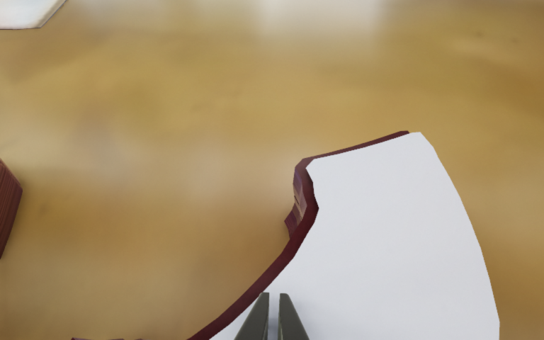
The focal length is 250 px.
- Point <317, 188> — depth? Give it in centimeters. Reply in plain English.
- I'd estimate 13.0 centimeters.
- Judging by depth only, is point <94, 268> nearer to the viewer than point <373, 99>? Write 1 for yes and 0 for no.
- 1
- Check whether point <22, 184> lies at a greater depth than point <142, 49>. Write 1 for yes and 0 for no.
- 0
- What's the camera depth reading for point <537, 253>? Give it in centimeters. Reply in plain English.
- Around 21.4 centimeters.
